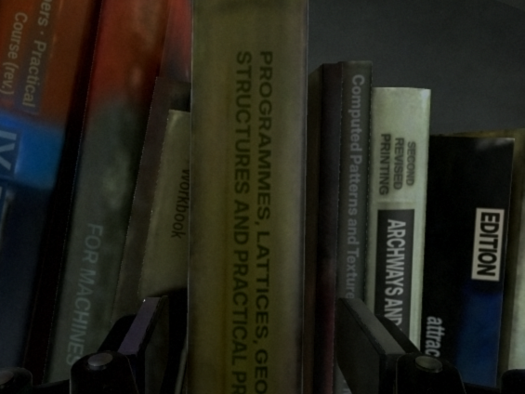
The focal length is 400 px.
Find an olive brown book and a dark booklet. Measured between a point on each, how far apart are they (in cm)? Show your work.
Olive brown book: pixel (229, 198), depth ≈ 10.0 cm
Dark booklet: pixel (349, 246), depth ≈ 15.1 cm
Difference in the image plane ≈ 5.0 cm
Depth difference = 15.1 - 10.0 = 5.1 cm
Distance = √(difference in the image plane² + depth difference²) = √(5.0² + 5.1²) = 7.1 cm
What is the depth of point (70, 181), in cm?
18.1
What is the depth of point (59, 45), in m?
0.159
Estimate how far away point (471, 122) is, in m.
0.321
